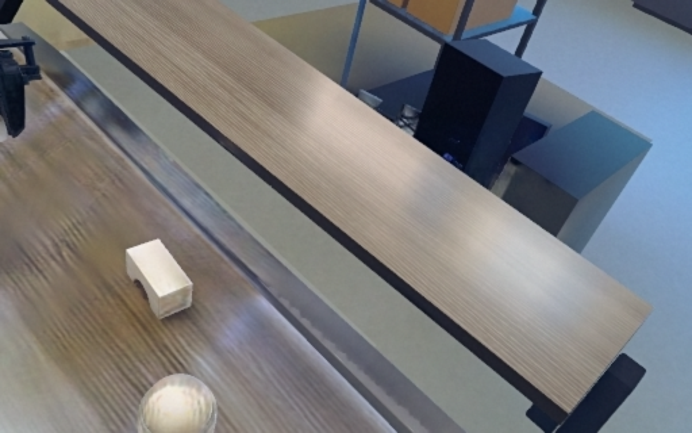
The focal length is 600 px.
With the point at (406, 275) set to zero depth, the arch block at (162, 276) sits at 8.2 cm.
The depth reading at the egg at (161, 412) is 35.8 cm.
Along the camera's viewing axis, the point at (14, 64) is 43.1 cm out.
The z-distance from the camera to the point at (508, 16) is 201.1 cm.
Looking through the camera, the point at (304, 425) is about 45.2 cm away.
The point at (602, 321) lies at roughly 41.6 cm from the camera.
